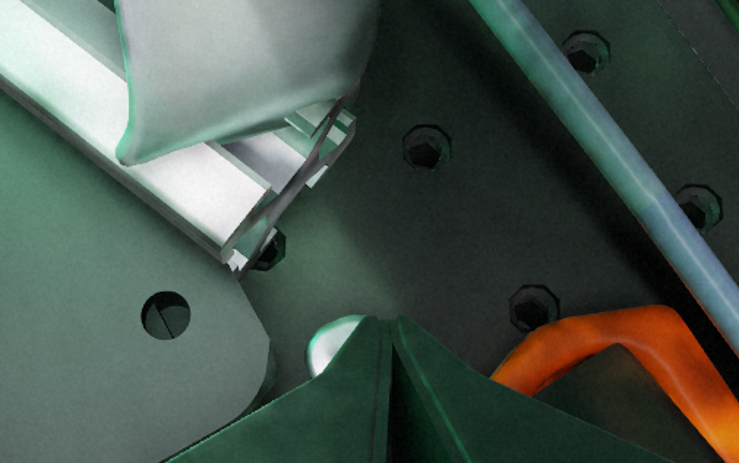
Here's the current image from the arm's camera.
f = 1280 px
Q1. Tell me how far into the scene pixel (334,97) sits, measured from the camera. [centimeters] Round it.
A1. 14 centimeters

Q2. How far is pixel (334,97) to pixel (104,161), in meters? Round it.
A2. 0.03 meters

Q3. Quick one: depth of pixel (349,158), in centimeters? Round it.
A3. 17 centimeters

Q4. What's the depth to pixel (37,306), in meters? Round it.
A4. 0.15 meters

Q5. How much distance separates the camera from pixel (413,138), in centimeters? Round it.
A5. 17 centimeters

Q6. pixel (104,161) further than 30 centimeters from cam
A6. no

